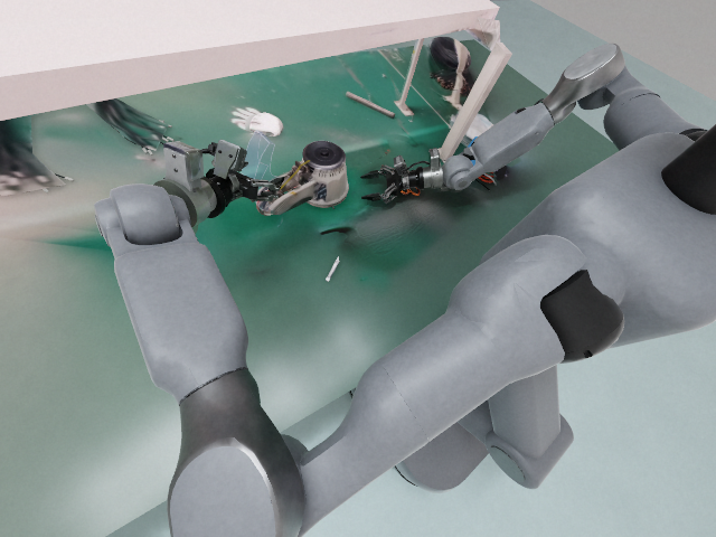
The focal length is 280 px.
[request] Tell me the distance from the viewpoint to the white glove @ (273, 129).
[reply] about 37.9 in
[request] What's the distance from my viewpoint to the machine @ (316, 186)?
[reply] about 30.7 in
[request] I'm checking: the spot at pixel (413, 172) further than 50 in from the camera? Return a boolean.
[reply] false
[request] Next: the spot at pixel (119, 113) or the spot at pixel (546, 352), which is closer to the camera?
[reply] the spot at pixel (546, 352)
